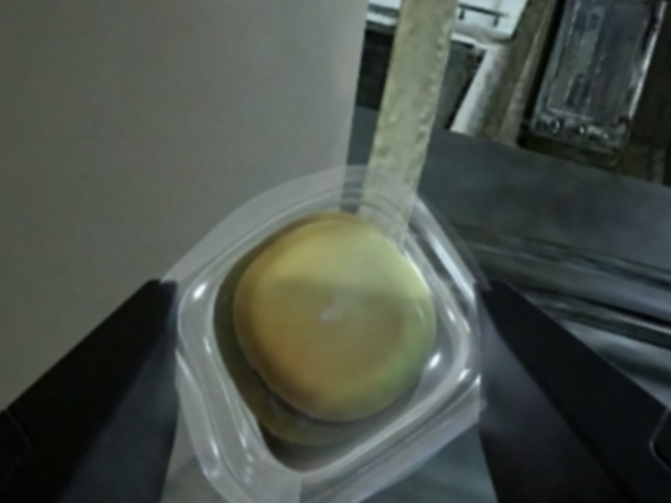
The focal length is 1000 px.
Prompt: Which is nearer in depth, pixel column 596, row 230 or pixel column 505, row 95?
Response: pixel column 596, row 230

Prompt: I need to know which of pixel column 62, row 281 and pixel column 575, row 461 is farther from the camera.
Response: pixel column 62, row 281

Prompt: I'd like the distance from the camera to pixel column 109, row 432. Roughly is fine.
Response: 9 centimetres

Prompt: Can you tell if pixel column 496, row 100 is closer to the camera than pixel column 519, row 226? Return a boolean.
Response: false

